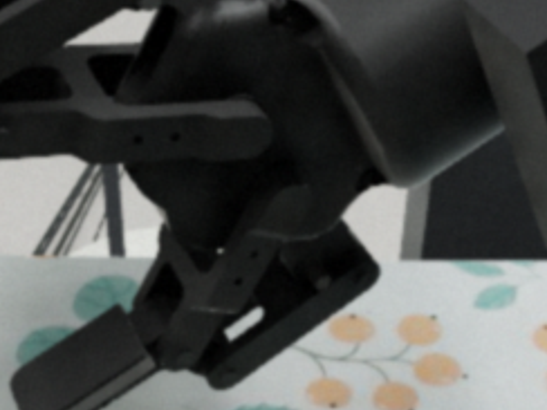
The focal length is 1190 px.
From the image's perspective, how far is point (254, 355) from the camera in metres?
0.342

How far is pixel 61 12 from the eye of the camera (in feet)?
0.824

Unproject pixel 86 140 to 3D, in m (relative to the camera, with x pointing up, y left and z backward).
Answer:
(0.015, 0.042, -0.269)

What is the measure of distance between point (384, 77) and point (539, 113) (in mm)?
46

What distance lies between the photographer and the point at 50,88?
0.931 ft

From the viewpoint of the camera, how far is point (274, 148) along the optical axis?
30.0 cm

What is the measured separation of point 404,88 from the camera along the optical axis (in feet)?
0.897

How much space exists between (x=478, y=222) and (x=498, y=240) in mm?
20

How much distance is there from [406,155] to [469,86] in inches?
0.87

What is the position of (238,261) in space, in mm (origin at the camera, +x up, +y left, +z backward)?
(-14, 9, -310)

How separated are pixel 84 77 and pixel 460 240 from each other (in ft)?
1.630

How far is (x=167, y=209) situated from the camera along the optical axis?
0.298 metres

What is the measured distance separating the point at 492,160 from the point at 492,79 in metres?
0.459

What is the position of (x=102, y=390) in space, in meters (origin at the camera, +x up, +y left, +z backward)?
(-0.050, 0.046, -0.326)

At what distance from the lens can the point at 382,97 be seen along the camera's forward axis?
0.273 metres

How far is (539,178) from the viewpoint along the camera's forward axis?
0.268m

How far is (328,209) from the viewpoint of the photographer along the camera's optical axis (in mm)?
321
